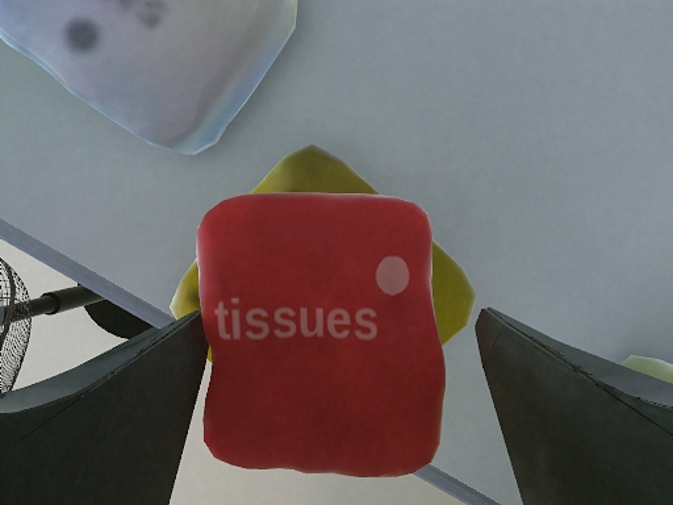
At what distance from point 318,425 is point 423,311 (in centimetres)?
4.4

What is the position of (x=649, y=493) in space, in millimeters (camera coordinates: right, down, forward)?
(48, 37, 71)

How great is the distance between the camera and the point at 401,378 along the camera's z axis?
0.129 m

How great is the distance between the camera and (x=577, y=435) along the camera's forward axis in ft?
0.298

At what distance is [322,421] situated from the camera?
0.429 ft

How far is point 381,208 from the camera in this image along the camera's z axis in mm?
132

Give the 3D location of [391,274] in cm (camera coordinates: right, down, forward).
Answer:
(1.5, 0.6, 13.1)

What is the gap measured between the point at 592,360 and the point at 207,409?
10.3 centimetres

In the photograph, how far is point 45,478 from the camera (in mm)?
73

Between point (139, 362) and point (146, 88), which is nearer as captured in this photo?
point (139, 362)

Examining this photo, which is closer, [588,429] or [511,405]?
[588,429]

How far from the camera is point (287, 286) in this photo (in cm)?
13.0

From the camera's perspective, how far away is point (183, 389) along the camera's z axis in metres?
0.129

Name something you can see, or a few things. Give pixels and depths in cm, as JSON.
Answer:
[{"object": "black wire floor fan", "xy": [78, 295], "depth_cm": 102.4}, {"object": "red pack", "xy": [362, 393], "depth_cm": 13.1}]

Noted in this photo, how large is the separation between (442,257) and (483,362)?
57 mm

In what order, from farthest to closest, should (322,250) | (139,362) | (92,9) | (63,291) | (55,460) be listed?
(63,291), (92,9), (322,250), (139,362), (55,460)

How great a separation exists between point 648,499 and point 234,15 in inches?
7.72

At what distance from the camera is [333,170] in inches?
7.41
